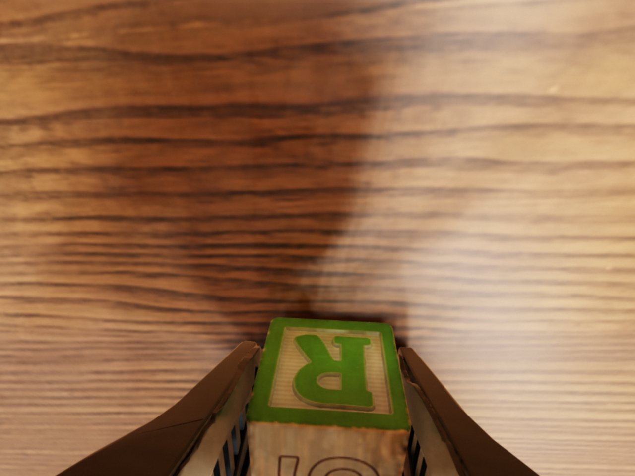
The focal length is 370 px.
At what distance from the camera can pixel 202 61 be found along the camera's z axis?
0.224ft

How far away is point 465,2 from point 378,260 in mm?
52

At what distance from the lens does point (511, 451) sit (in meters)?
0.11

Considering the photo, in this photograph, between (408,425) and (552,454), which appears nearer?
(408,425)

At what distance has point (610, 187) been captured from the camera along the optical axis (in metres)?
0.07

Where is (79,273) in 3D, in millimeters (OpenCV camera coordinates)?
(-59, 9, 92)

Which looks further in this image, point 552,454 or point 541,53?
point 552,454

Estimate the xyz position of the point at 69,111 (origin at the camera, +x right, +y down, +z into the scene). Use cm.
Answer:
(-5.0, -2.5, 7.4)

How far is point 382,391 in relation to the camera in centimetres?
7.2

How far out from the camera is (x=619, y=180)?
2.92 inches

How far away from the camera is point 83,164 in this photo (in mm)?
79

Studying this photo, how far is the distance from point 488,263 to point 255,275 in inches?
2.14

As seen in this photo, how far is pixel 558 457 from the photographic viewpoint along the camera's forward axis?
11.3 cm

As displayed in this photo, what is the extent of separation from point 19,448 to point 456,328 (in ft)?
0.49

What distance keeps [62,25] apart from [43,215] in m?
0.04

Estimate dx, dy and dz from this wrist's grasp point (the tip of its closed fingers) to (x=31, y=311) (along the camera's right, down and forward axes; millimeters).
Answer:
(-79, -13, 2)

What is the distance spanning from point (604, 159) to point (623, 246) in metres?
0.02

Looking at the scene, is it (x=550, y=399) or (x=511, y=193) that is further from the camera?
(x=550, y=399)

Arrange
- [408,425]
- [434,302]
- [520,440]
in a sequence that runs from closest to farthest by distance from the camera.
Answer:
[408,425]
[434,302]
[520,440]

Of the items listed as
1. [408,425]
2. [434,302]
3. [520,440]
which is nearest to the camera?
[408,425]

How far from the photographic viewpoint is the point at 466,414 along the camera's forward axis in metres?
0.06

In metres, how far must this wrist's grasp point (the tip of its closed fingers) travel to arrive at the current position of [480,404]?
0.05

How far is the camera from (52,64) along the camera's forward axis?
70mm

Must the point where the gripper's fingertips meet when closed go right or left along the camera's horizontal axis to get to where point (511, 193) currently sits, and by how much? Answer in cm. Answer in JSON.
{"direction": "right", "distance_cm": 3.7}

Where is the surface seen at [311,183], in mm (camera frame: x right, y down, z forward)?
(-1, -11, 78)

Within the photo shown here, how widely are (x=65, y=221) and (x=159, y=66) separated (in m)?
0.04

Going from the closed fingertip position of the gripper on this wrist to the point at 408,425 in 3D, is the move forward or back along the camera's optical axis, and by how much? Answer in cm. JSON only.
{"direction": "back", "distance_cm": 3.2}
